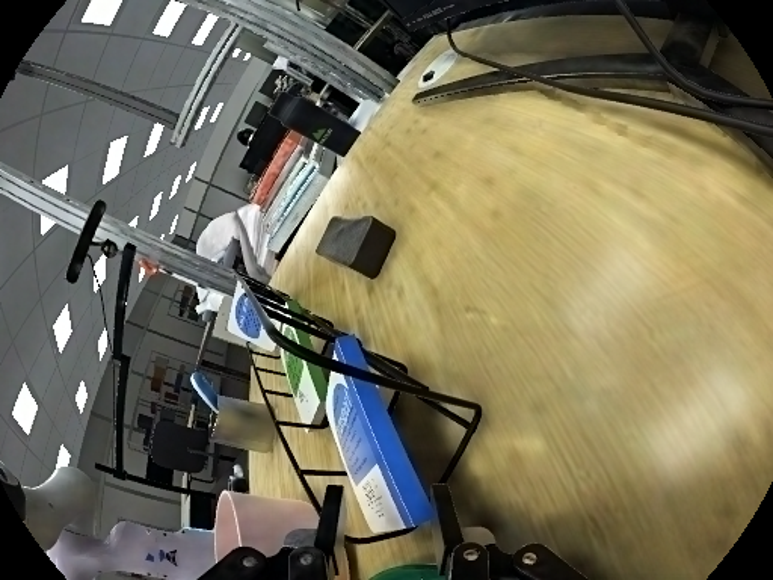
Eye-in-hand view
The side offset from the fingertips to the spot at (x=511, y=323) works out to 0.064 m right.
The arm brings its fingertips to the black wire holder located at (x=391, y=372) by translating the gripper 0.001 m right, 0.054 m up and 0.024 m forward.
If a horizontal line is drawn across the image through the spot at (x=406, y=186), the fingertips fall below it.
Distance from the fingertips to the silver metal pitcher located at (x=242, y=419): 0.301 m.
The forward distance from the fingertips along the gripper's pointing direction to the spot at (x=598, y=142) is 0.031 m.
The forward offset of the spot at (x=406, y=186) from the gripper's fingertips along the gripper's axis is 0.196 m.
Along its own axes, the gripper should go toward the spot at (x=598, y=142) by 0.122 m right and 0.176 m up.
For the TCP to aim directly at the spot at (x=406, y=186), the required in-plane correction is 0.020 m right and 0.183 m up.
